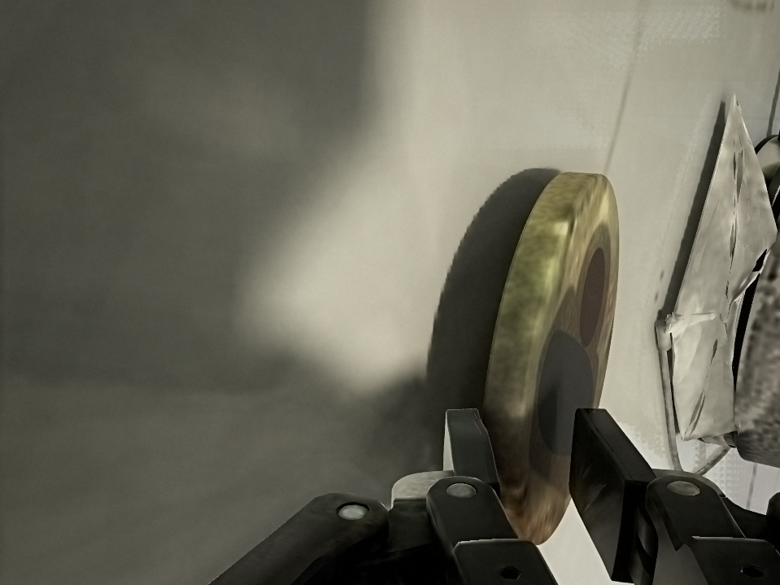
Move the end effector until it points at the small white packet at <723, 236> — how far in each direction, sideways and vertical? Shift it 10.8 centimeters to the right and 2.5 centimeters up.
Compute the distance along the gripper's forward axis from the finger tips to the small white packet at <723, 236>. 14.8 centimeters or so.
